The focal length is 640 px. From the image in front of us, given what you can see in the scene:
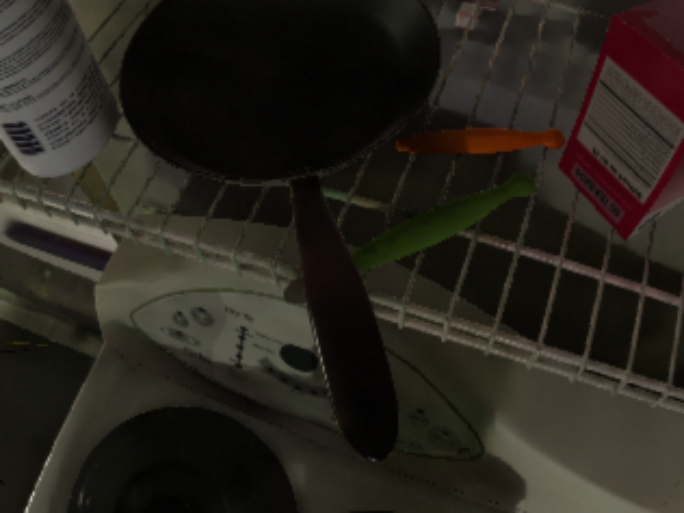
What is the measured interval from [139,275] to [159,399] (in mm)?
142

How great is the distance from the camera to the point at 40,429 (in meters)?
1.534

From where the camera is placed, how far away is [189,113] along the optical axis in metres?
0.410

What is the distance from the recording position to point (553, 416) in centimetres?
51.7

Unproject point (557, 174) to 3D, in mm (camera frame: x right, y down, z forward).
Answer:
(237, -95, 680)

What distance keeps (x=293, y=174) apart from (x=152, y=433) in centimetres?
37.7

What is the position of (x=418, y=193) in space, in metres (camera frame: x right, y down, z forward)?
(0.098, -0.081, 0.814)

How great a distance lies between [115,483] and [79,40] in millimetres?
420

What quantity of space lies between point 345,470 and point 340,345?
1.237 ft

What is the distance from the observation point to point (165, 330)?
59.9cm

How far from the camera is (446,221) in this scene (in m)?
0.351

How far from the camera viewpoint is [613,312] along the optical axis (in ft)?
2.856

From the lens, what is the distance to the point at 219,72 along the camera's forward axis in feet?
1.401

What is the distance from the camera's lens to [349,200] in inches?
14.69
